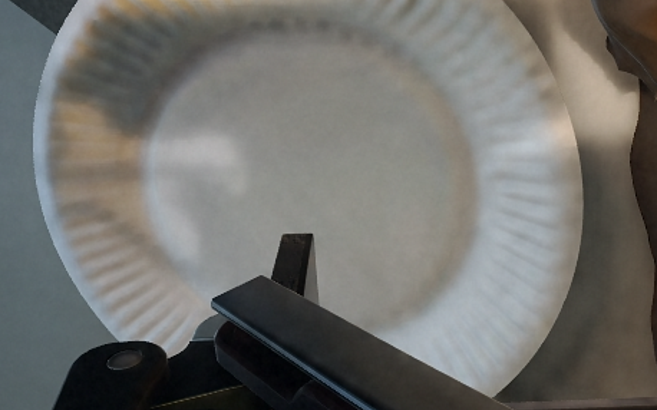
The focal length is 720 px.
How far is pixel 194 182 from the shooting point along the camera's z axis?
12.58 inches

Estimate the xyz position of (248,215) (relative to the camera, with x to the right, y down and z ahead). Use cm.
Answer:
(-3.5, 0.5, 32.0)

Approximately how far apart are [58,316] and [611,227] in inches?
33.17

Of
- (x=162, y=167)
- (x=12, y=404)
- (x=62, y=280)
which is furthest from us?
(x=62, y=280)

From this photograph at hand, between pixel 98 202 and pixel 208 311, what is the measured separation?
0.071 meters

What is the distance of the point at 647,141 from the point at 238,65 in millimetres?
162

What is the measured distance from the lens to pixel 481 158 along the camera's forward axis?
28.6cm

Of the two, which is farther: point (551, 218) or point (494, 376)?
point (494, 376)

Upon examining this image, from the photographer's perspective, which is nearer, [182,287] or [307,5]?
[307,5]

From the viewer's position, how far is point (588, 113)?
0.894ft

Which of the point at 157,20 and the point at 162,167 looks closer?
the point at 157,20

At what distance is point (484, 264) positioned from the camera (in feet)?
0.982

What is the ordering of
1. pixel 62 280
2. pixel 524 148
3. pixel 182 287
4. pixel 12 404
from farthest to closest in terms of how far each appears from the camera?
pixel 62 280
pixel 12 404
pixel 182 287
pixel 524 148

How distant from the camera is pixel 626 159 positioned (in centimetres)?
27.6

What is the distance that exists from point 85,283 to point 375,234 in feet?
0.441

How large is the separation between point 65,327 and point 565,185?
84.1 centimetres

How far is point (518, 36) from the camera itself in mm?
251

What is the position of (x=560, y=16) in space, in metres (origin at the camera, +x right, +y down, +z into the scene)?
(0.085, -0.069, 0.261)

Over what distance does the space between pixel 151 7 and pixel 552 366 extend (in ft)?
0.746

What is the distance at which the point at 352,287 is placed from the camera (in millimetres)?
323

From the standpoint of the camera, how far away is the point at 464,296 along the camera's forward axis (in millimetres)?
308

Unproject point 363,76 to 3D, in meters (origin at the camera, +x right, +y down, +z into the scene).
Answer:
(0.014, -0.051, 0.284)

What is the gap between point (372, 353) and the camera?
3.58 inches
